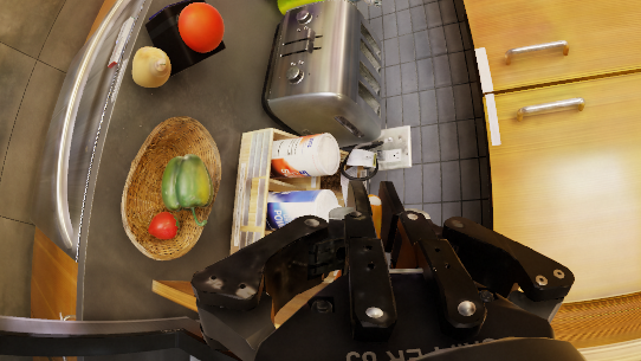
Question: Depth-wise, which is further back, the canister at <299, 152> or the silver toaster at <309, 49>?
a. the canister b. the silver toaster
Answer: b.

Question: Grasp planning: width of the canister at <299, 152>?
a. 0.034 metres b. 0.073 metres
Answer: b.

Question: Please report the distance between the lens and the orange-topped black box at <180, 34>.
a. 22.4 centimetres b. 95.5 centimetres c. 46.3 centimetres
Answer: c.

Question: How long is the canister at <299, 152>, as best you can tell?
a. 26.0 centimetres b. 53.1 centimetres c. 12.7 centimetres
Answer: c.

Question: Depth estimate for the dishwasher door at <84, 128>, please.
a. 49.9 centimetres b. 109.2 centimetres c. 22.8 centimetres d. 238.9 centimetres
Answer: a.

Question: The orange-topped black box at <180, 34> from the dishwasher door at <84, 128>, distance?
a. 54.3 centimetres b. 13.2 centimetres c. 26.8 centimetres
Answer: c.

